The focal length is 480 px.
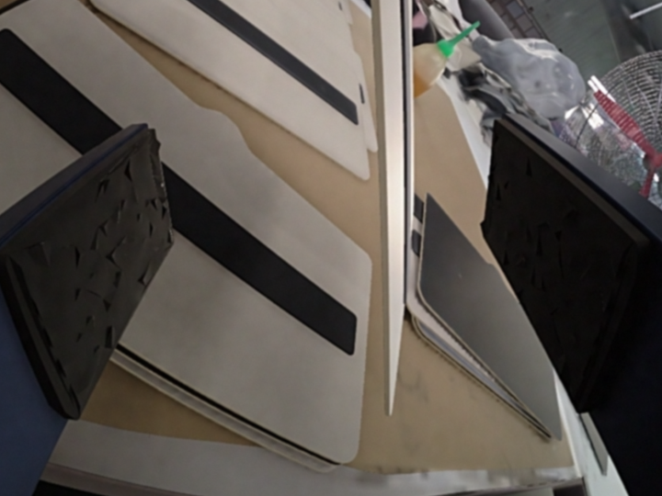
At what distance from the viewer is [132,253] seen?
7.6 cm

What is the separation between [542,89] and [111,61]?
1351 millimetres

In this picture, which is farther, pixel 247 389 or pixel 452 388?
pixel 452 388

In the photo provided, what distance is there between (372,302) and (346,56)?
0.311m

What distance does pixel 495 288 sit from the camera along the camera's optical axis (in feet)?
1.663

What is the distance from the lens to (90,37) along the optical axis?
0.229 meters

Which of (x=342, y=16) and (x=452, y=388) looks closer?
(x=452, y=388)

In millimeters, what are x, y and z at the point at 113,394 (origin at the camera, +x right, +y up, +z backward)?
(-85, -58, -168)

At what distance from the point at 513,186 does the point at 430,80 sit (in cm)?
63.7

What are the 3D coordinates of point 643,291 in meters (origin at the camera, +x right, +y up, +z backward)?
(0.032, -0.005, -0.042)

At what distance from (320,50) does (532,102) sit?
1.056m

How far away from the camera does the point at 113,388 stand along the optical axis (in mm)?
170

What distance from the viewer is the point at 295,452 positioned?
8.61 inches

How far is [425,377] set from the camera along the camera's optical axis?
0.343 meters

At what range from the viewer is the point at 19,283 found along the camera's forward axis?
0.045 meters

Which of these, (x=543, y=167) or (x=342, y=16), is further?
(x=342, y=16)

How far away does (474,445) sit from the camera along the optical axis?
349mm
